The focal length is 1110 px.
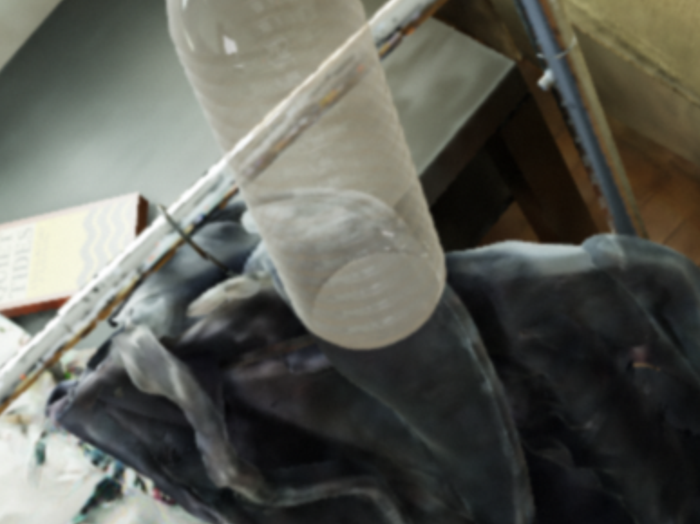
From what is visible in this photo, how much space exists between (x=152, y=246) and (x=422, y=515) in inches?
23.80

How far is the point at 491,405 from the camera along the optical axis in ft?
2.637

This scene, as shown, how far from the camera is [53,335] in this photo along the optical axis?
567 mm

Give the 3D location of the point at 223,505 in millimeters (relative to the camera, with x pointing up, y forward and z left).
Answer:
(-188, 865, 98)

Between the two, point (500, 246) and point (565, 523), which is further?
point (565, 523)

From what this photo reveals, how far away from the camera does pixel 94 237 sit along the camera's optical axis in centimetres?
111.1

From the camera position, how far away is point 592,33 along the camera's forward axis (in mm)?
1135

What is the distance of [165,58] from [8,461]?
46.8 centimetres

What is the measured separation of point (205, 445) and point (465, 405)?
19.2 centimetres

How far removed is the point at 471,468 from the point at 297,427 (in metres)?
0.140

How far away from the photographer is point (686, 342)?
755 millimetres

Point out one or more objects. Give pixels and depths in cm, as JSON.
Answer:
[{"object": "water bottle", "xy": [377, 244], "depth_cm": 40.1}]

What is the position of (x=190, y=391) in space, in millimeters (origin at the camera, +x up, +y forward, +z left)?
(-80, 685, 98)

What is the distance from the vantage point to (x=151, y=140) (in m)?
1.162

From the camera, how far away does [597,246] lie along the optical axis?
2.124 feet

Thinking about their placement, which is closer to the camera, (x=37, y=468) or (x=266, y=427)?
(x=266, y=427)

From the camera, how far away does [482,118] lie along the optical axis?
1.038 meters

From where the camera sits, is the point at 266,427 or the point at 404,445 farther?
the point at 404,445
